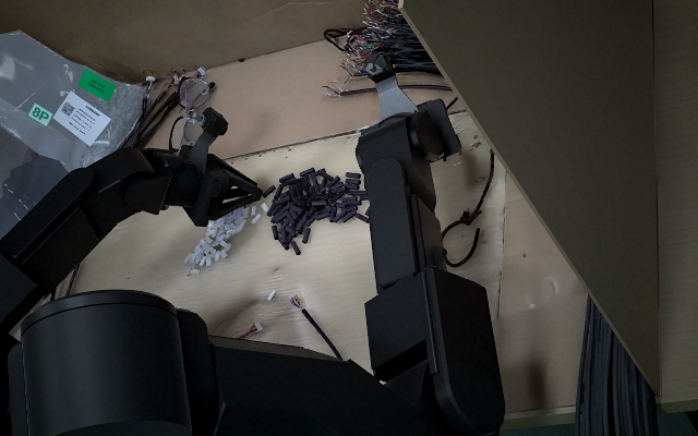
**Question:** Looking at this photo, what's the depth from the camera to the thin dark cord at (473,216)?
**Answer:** The camera is 153 centimeters from the thin dark cord at (473,216).

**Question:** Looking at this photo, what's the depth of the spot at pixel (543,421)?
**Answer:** The camera is 136 centimeters from the spot at pixel (543,421).

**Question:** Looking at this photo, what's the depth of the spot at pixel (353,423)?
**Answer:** The camera is 110 centimeters from the spot at pixel (353,423).

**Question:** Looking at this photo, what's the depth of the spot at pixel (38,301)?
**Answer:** The camera is 150 centimeters from the spot at pixel (38,301).

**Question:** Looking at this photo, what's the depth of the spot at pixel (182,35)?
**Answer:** The camera is 186 centimeters from the spot at pixel (182,35).

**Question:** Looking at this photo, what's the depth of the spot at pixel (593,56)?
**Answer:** The camera is 129 centimeters from the spot at pixel (593,56).

